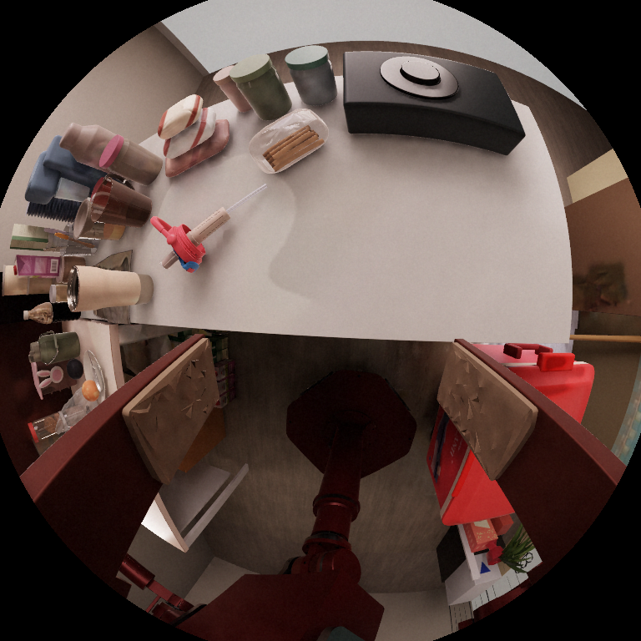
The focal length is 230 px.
The distance from the camera to the grey jar at x=305, y=68 is 229 mm.
The z-distance from the camera to the green jar at x=271, y=101 is 300 mm.
The distance from the camera to the beige tumbler at x=90, y=290 exceeds that to the table stove at x=467, y=102 by 63 mm.
The spot at pixel x=318, y=97 is at a depth of 309 mm.
Between the spot at pixel x=364, y=69 and the pink-lidded jar at x=122, y=151, the one that lies farther from the camera is the pink-lidded jar at x=122, y=151.
